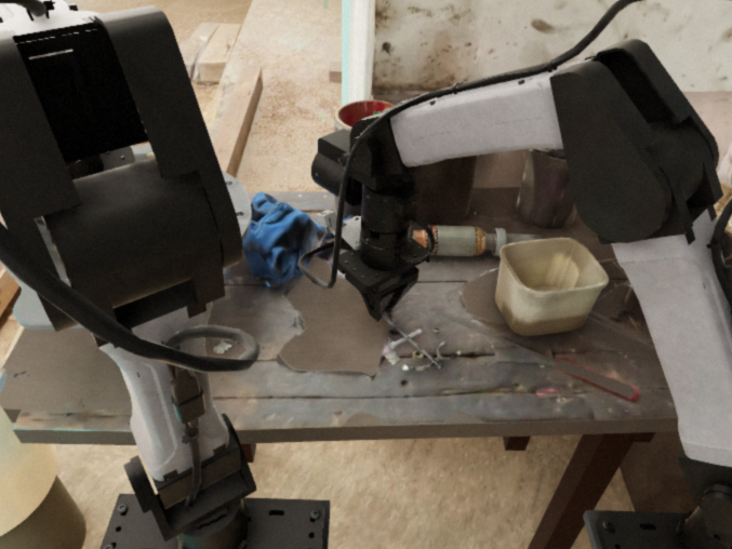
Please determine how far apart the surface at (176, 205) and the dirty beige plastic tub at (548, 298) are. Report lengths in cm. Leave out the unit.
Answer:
54.9
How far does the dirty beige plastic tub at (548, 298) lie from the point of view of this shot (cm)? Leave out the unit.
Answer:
70.8
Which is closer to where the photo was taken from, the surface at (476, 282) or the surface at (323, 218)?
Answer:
surface at (323, 218)
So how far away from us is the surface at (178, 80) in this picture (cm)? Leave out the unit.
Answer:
25.2
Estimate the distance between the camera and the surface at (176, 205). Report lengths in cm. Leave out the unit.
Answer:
25.7
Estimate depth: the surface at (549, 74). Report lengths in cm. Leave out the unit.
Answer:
42.8
